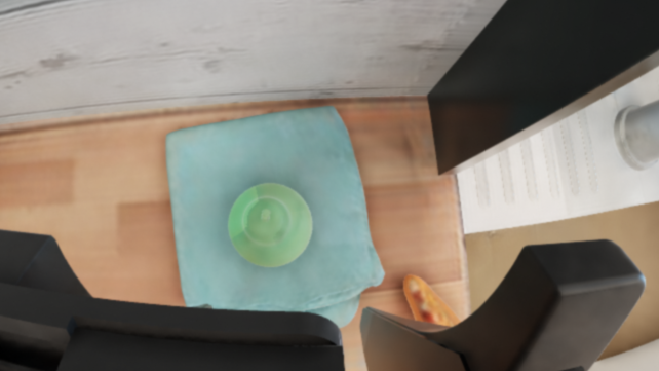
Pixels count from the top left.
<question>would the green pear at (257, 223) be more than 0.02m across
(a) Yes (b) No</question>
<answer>(a)</answer>
